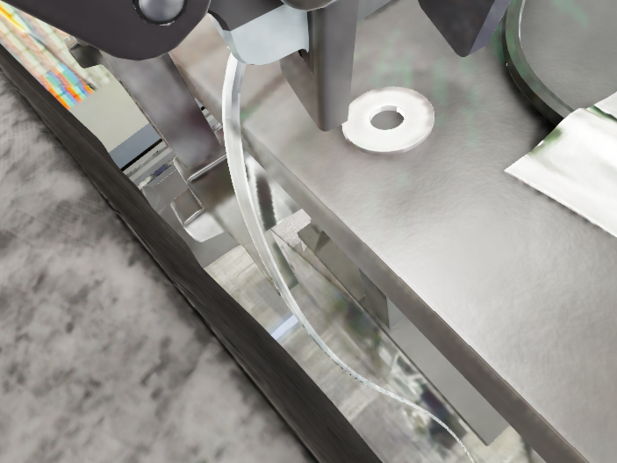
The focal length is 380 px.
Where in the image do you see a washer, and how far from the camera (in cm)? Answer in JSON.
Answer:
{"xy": [423, 119], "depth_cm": 9.2}

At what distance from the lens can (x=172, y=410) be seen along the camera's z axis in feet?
0.30

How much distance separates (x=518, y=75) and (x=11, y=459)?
0.15 meters

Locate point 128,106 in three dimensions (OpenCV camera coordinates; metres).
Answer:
(-0.587, -0.407, 1.249)

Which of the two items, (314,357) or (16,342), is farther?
(314,357)

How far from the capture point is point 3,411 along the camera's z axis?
101mm

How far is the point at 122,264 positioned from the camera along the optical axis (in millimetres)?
119

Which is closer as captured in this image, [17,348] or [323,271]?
[17,348]

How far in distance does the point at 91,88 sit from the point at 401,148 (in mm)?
1313

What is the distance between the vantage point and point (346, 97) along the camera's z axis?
0.08 meters

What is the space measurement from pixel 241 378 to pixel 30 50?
49.22 inches

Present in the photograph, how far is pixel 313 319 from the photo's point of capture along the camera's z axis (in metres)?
1.01

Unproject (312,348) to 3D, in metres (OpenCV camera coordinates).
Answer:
(0.011, 0.295, 0.971)

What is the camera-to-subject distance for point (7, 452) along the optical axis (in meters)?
0.10

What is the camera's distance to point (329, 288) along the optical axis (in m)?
1.04

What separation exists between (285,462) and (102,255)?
8.4 cm

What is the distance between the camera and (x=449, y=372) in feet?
2.62

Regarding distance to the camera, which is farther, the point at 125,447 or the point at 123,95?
the point at 123,95
